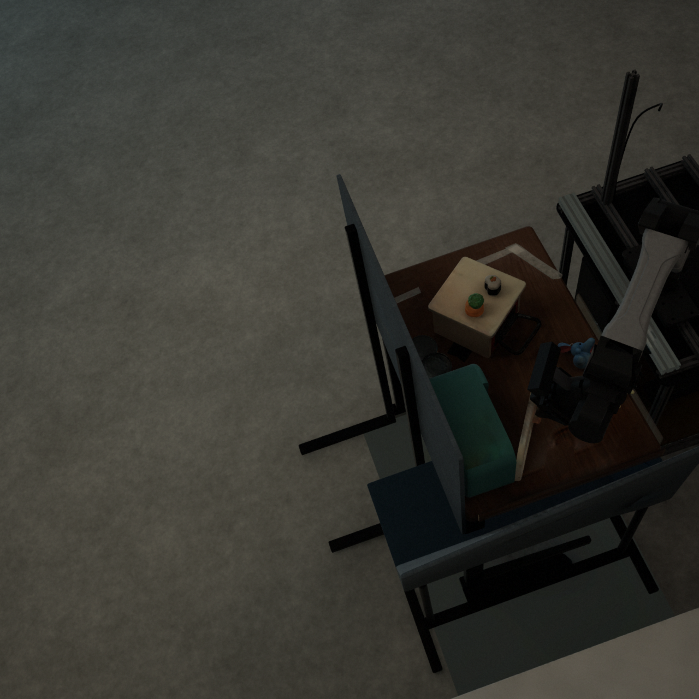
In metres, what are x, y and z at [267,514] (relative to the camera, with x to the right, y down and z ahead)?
(-0.230, 0.463, 2.237)

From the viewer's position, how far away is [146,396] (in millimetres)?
2486

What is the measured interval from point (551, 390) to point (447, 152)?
164.8 centimetres

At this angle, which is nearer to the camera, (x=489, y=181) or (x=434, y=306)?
(x=434, y=306)

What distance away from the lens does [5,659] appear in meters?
2.131

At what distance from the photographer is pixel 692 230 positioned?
1199 millimetres

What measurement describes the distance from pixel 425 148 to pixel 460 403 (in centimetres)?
163.1

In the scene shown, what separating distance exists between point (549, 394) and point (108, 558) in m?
1.432

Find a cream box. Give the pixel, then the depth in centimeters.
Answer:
(455, 317), 159.2 centimeters

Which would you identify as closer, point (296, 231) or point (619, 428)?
point (619, 428)

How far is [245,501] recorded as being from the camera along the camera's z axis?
226.6 centimetres

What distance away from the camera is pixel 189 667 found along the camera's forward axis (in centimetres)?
205.6

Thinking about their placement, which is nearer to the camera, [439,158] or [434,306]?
[434,306]

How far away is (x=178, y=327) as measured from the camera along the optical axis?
260.2 centimetres

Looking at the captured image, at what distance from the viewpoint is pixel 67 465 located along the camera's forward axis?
2.402 m

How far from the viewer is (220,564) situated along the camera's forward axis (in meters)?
2.181

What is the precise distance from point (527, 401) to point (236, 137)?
1861 mm

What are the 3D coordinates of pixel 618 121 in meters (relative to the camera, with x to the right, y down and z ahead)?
(0.538, -0.456, 1.588)
